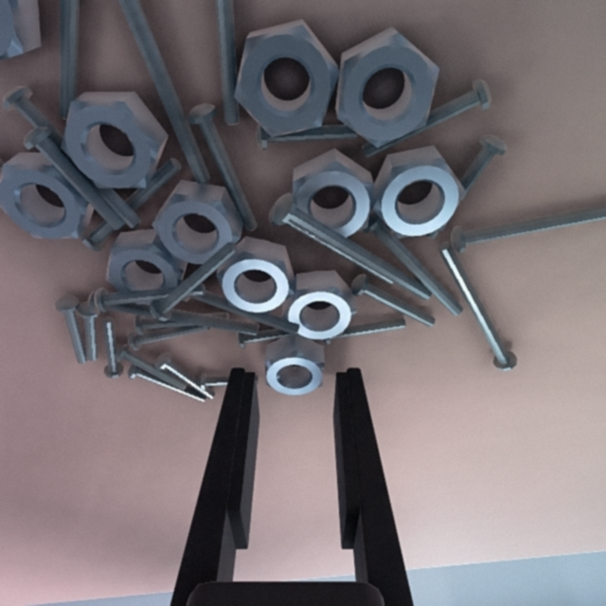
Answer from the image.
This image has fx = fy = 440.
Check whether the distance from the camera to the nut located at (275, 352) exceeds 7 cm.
Yes
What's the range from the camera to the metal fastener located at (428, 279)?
That's 11.8 cm.
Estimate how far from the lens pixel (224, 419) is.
Somewhere near 11.5 cm.
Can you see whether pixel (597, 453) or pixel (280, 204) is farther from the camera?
Pixel (597, 453), by depth.
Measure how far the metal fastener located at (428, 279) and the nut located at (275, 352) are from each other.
Somewhere around 4.9 cm.
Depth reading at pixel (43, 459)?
About 18.0 cm.
